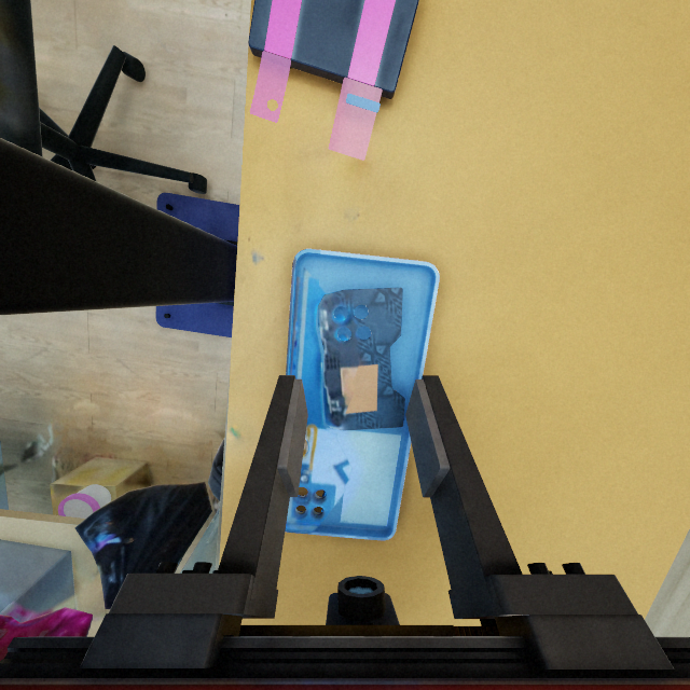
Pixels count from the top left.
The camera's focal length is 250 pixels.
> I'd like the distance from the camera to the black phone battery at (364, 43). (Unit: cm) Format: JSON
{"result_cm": 10.5}
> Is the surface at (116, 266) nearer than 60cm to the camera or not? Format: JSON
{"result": true}
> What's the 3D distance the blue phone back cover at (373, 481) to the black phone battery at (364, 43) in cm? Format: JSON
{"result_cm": 21.3}
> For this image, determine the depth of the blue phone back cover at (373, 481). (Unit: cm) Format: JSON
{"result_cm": 14.9}
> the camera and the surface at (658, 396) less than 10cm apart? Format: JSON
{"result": false}
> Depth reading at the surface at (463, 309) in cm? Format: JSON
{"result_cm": 13.4}
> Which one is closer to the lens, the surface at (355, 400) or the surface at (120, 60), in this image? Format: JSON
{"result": "surface at (355, 400)"}
